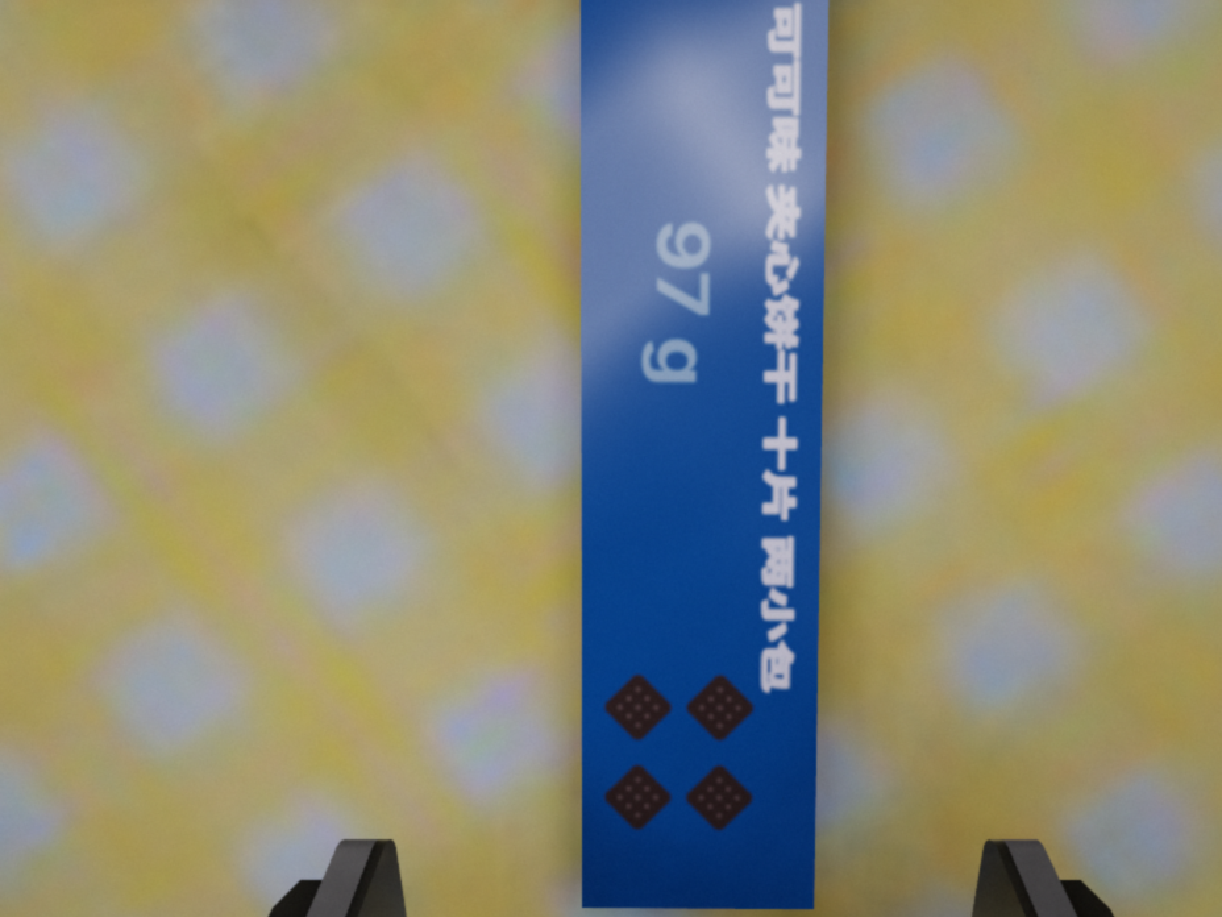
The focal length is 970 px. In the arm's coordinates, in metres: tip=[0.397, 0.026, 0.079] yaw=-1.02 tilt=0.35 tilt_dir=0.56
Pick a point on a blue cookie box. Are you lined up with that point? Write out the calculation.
Blue cookie box: at (747, 439)
Going straight down, the gripper lands at: (686, 763)
Offset right in the picture ≈ 0.012 m
Offset up in the picture ≈ 0.063 m
Picture right, in the arm's axes = (cos(yaw), sin(yaw)) = (cos(-1.02), sin(-1.02)) = (0.523, -0.852)
Picture up, in the arm's axes = (-sin(yaw), cos(yaw)) = (0.852, 0.523)
Move = offset right * picture right + offset up * picture up = 0.012 * (0.523, -0.852) + 0.063 * (0.852, 0.523) = (0.060, 0.023) m
Goal = tip + move = (0.397, 0.026) + (0.060, 0.023) = (0.457, 0.049) m
Length of the move = sqrt(0.060^2 + 0.023^2) = 0.064 m
Lined up (within 0.02 m)? 0.064 >= 0.02, so no
